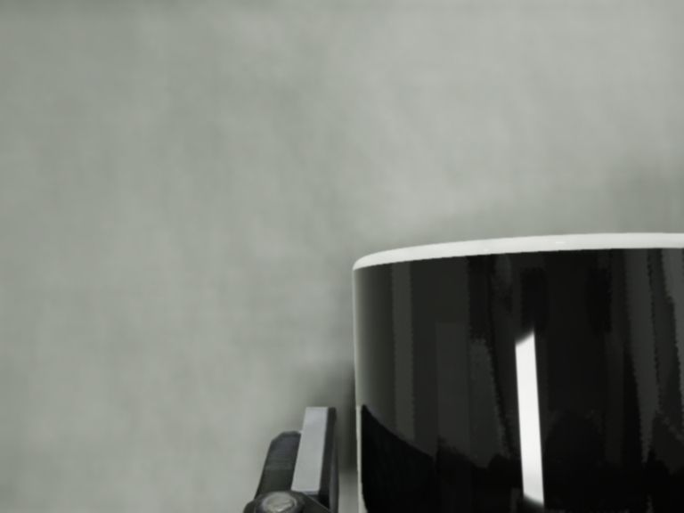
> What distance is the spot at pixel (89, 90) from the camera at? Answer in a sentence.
The spot at pixel (89, 90) lies at roughly 6.5in from the camera.
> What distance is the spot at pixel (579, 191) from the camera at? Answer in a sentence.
The spot at pixel (579, 191) lies at roughly 8.0in from the camera.
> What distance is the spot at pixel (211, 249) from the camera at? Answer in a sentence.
The spot at pixel (211, 249) lies at roughly 6.7in from the camera.
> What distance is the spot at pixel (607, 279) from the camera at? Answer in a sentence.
The spot at pixel (607, 279) lies at roughly 4.3in from the camera.
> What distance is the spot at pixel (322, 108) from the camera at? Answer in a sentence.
The spot at pixel (322, 108) lies at roughly 7.1in from the camera.
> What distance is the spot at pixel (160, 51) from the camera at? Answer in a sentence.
The spot at pixel (160, 51) lies at roughly 6.7in from the camera.
